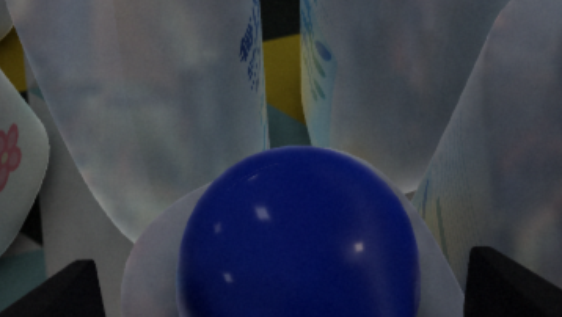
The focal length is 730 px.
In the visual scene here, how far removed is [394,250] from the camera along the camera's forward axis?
87 mm

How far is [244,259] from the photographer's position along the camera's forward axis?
0.283 feet

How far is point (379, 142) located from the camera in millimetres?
250

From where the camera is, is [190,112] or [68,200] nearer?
[190,112]

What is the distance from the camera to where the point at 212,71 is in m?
0.180

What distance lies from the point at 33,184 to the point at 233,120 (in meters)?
0.166

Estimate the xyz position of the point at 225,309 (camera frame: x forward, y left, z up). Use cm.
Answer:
(8.5, 0.6, -1.7)

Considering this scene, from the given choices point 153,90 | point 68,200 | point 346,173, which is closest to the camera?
point 346,173

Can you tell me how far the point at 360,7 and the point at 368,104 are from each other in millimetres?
42

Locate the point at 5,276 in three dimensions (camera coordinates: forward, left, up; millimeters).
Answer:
(331, 124, -53)

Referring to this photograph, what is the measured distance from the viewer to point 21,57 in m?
0.371

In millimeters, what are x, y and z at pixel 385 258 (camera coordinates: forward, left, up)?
(87, -12, -12)

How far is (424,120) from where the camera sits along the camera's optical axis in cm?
23.5

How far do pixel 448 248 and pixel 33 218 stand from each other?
0.712ft

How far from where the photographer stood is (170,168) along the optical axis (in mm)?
205

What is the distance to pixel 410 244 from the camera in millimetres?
89

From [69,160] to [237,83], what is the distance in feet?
0.598

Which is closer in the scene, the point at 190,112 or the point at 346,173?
the point at 346,173

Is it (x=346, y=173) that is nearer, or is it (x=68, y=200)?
(x=346, y=173)

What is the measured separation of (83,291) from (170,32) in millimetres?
82

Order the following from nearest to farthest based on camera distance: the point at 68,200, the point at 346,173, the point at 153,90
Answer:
1. the point at 346,173
2. the point at 153,90
3. the point at 68,200

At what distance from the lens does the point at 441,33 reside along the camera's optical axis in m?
0.200

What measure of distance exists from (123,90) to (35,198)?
186 mm
